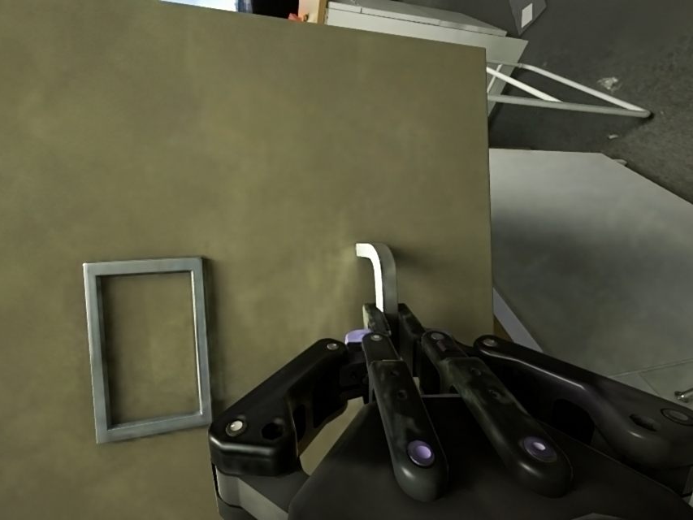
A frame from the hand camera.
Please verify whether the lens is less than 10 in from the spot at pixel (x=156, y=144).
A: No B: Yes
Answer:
B
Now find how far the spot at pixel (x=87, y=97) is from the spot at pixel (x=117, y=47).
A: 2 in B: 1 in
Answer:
B
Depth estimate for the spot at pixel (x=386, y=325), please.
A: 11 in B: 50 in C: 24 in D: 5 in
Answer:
D
